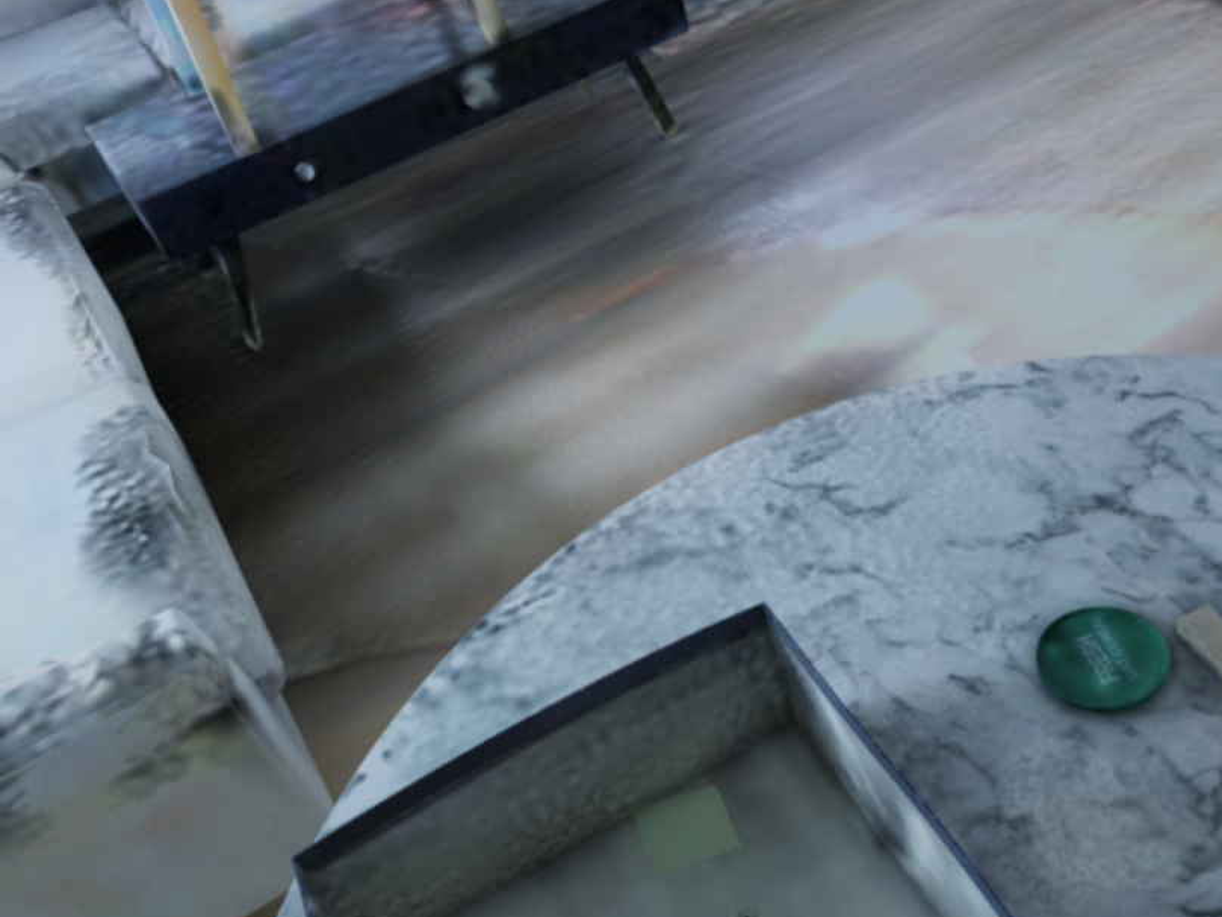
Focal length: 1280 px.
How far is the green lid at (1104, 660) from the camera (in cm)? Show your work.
Actual span ≈ 8.4 cm
Endpoints: (1036, 660), (1170, 660)
Span in pixels = 1170 - 1036 = 134 px
Distance = focal length × actual span / span in pixels = 1280 × 8.4 / 134 = 80.2 cm
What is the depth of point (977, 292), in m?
2.439
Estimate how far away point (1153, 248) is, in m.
2.444
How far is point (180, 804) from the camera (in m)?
1.404
